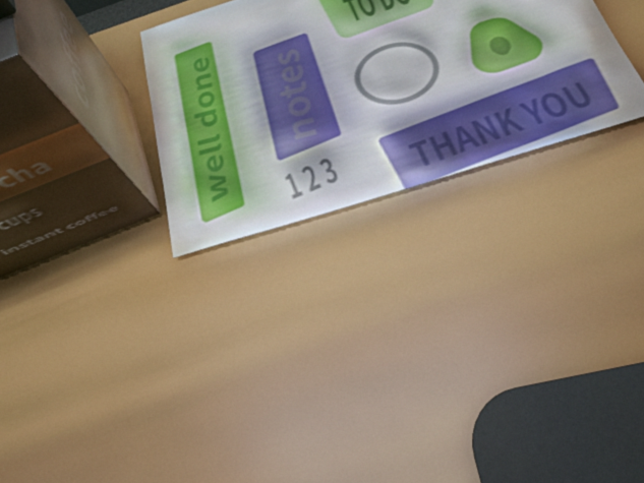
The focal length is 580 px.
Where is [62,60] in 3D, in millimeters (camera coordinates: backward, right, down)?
(-195, -86, -60)

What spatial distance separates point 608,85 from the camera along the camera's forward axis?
23.2 cm

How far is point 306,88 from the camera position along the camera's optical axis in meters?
0.25

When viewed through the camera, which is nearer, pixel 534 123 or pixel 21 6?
pixel 21 6

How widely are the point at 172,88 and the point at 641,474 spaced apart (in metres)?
0.23

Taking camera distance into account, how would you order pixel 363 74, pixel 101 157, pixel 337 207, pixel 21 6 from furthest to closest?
pixel 363 74, pixel 337 207, pixel 101 157, pixel 21 6

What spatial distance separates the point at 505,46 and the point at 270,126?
106mm

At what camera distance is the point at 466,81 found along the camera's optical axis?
0.24 metres

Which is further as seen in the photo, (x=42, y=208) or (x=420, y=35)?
(x=420, y=35)

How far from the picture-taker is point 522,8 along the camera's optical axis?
255 millimetres

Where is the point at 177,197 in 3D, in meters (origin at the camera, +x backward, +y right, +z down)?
(-0.243, -0.060, -0.018)

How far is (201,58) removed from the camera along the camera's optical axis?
270 mm

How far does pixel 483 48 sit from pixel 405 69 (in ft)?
0.11

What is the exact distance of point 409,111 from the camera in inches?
9.52

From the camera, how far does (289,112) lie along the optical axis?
9.88 inches

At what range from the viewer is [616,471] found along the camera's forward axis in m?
0.18

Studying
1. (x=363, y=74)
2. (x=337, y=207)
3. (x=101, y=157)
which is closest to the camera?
(x=101, y=157)

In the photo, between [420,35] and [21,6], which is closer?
[21,6]

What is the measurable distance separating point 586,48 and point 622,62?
0.01 metres

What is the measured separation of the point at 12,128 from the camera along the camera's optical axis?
0.592 feet

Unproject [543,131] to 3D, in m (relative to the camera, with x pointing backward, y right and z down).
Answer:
(-0.228, 0.087, -0.043)

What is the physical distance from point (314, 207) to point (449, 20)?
0.349 feet
